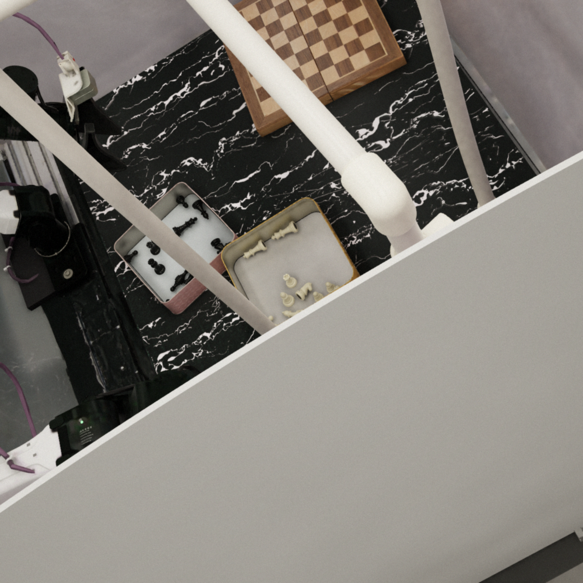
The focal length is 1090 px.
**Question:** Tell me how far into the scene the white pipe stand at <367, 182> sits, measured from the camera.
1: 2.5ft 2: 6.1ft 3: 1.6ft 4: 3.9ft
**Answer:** 1

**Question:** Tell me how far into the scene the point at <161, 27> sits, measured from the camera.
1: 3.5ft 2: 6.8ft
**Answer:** 2

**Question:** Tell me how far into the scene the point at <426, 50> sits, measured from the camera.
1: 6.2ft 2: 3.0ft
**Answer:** 1

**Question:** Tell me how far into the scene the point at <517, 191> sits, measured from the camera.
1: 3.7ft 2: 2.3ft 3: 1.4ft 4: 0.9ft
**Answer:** 2

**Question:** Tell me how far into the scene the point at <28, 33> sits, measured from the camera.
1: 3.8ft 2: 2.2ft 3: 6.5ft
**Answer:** 3

